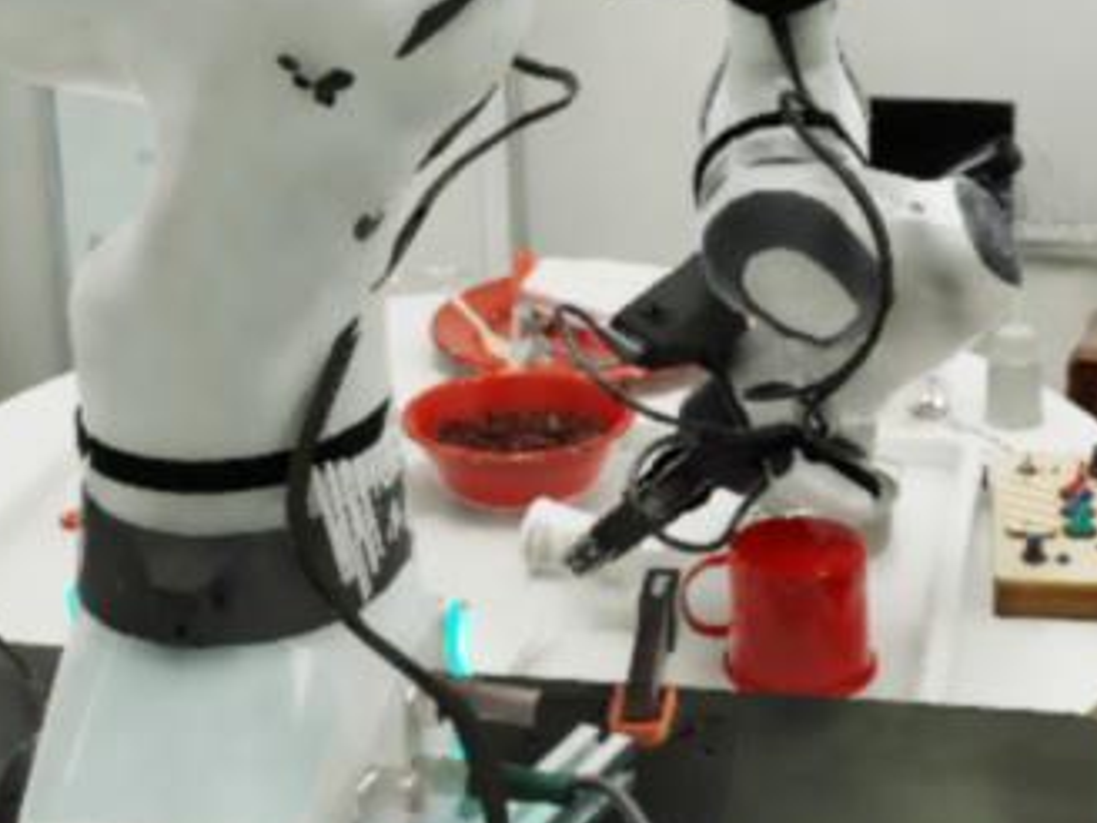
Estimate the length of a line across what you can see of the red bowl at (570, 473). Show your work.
Real span: about 13.8 cm
Edge pixels: (411, 439), (617, 439)
Span in the image = 617 - 411 = 206 px
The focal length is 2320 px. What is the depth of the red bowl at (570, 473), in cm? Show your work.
Depth = focal length * real span / span in the image = 2320 * 13.8 / 206 = 155.4 cm
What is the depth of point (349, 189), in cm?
75.2
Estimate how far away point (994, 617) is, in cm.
142.4
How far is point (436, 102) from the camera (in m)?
0.722
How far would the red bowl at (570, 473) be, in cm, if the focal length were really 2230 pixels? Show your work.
Depth = focal length * real span / span in the image = 2230 * 13.8 / 206 = 149.4 cm
